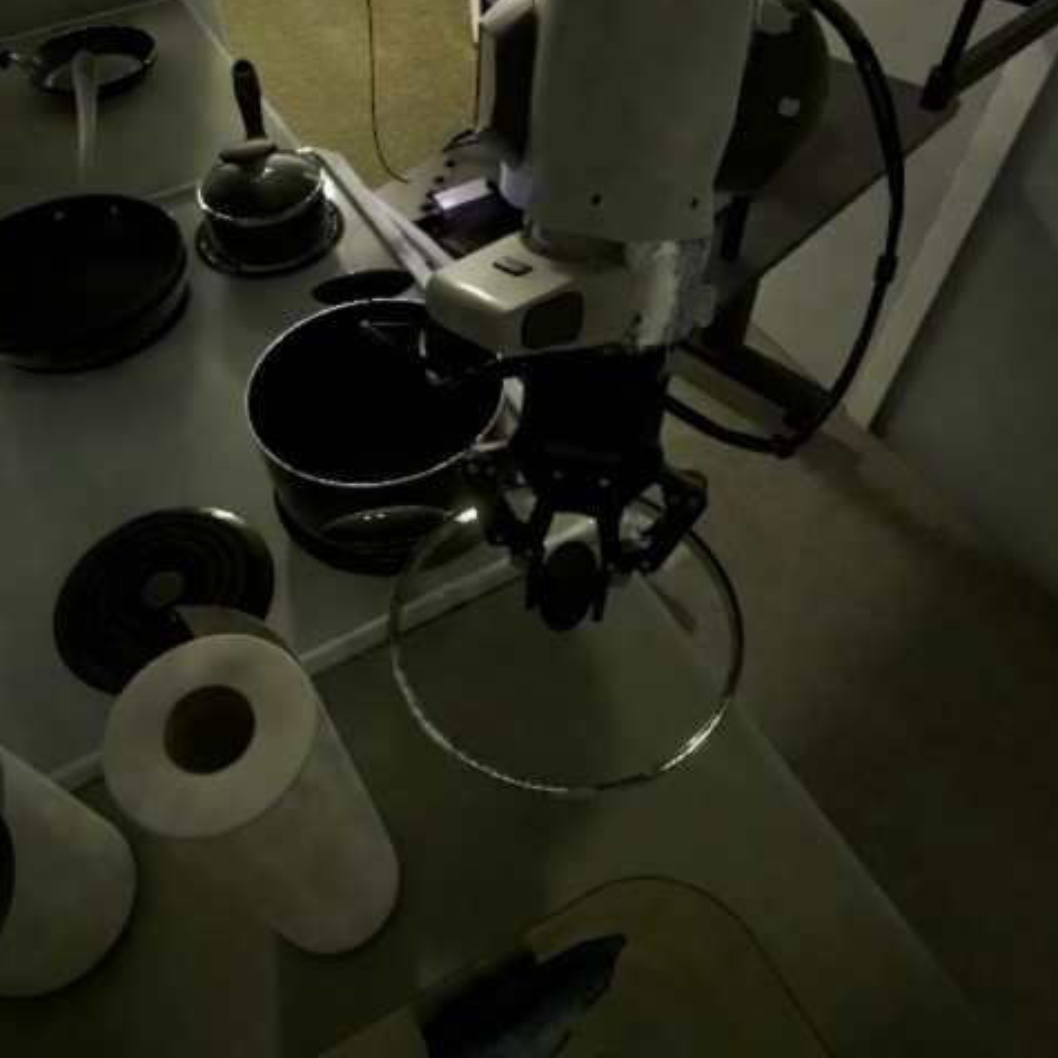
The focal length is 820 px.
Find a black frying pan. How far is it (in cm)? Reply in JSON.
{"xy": [50, 59], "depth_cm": 130.0}
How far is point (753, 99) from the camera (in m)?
0.401
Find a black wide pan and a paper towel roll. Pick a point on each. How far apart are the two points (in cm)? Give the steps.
Black wide pan: at (85, 295), depth ~ 95.6 cm
Paper towel roll: at (299, 816), depth ~ 35.1 cm
Gap in the image plane ~ 54.7 cm
Depth gap = 95.6 - 35.1 = 60.5 cm
Total distance = sqrt(gap in the image plane**2 + depth gap**2) = sqrt(54.7**2 + 60.5**2) = 81.6 cm
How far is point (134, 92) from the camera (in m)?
1.262
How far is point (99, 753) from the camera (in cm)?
64.1
